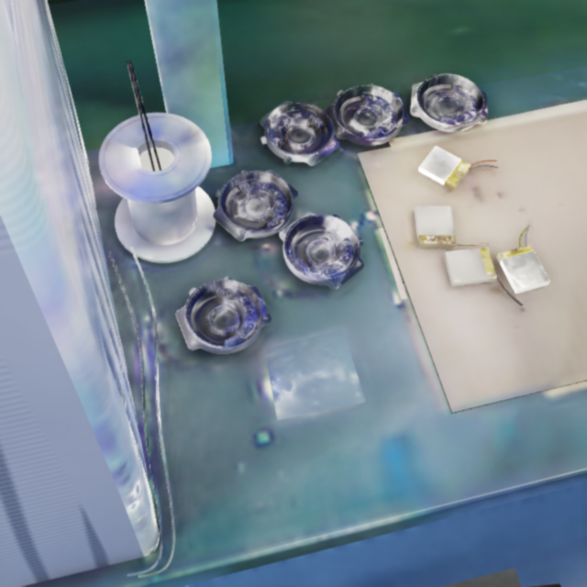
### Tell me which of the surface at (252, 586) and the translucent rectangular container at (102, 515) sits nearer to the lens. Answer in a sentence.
The surface at (252, 586) and the translucent rectangular container at (102, 515) differ in depth, and the closer of them is the translucent rectangular container at (102, 515).

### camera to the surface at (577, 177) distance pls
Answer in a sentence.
Looking through the camera, the surface at (577, 177) is about 52.8cm away.

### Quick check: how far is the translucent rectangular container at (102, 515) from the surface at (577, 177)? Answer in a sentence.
A string stretched from the translucent rectangular container at (102, 515) to the surface at (577, 177) would measure 35.4cm.

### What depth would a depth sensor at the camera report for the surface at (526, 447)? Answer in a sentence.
From the lens, the surface at (526, 447) is about 44.2cm away.

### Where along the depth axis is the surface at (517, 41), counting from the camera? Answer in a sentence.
The surface at (517, 41) is at a depth of 58.6cm.

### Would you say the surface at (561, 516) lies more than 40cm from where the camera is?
Yes.

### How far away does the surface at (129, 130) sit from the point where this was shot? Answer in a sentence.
Looking through the camera, the surface at (129, 130) is about 45.6cm away.

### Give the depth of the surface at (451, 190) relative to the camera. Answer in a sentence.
By my estimate, the surface at (451, 190) is 51.9cm from the camera.

